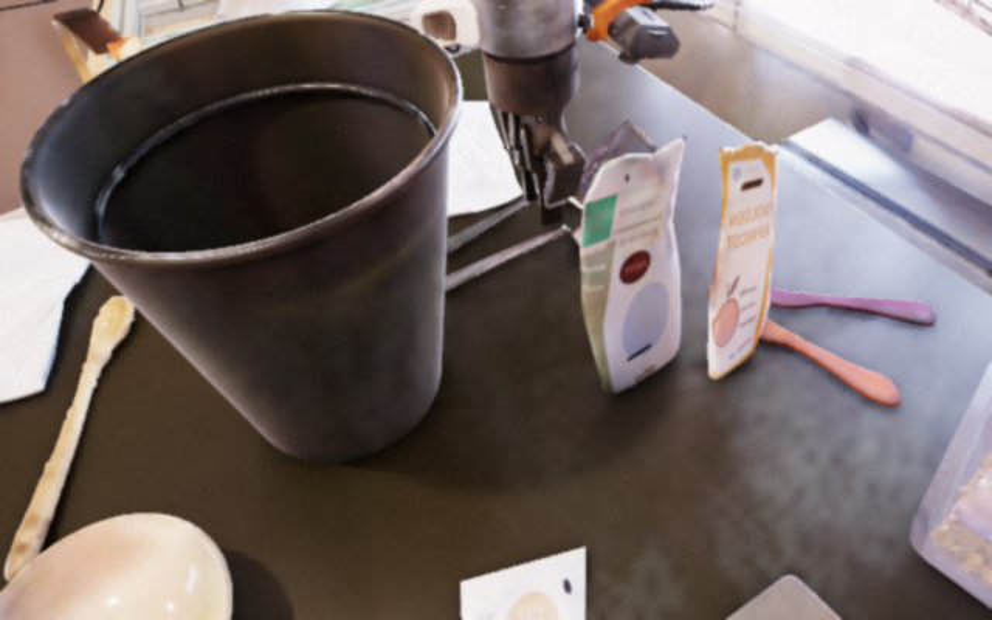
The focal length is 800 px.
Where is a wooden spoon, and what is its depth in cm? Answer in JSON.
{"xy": [56, 471], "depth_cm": 65.3}
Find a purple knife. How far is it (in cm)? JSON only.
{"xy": [850, 303], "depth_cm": 69.3}
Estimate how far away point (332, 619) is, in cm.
55.0
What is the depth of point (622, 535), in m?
0.570
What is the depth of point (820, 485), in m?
0.581
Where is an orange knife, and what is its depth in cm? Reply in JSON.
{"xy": [864, 377], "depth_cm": 63.7}
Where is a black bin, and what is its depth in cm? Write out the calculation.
Location: (210, 188)
Edges: (144, 49), (443, 325)
Apparent size = sqrt((443 - 144)^2 + (325 - 49)^2) = 407 px
Real size: about 29.4 cm
Distance from the camera = focal length * real size / apparent size = 800 * 29.4 / 407 = 57.8 cm
